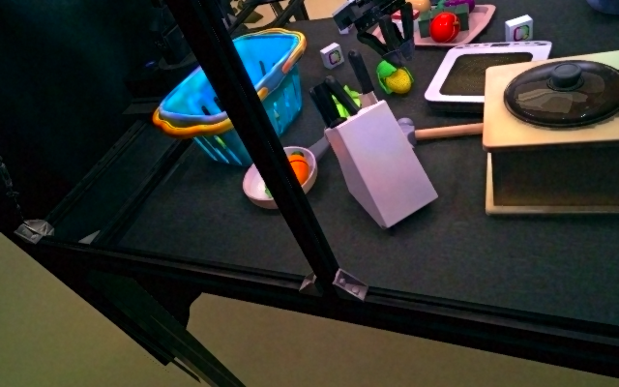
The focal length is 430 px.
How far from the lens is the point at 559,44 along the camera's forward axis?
0.703 m

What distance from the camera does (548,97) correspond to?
440 mm

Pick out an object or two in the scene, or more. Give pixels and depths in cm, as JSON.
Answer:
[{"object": "white knife block", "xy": [389, 167], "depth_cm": 51.6}, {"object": "dark pot lid", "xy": [541, 93], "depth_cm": 44.7}, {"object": "toy knife", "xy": [370, 98], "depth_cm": 52.2}]

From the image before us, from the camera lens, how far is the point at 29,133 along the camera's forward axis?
0.782 m

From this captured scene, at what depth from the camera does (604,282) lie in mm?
419

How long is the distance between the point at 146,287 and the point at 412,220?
76.1cm

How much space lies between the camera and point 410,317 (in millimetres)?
457

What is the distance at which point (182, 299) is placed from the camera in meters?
1.205

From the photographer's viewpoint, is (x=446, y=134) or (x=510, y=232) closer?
(x=510, y=232)

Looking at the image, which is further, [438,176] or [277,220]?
[277,220]

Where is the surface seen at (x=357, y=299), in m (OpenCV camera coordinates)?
(0.051, 0.113, 0.463)

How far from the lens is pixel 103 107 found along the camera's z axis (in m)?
0.960

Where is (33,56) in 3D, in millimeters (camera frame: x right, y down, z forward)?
(-499, -247, 783)

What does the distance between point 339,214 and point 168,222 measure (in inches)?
11.58

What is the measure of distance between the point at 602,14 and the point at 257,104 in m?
0.700

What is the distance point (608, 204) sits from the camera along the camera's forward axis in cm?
45.9

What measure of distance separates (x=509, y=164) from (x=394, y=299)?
0.187m

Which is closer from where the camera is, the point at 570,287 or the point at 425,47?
the point at 570,287
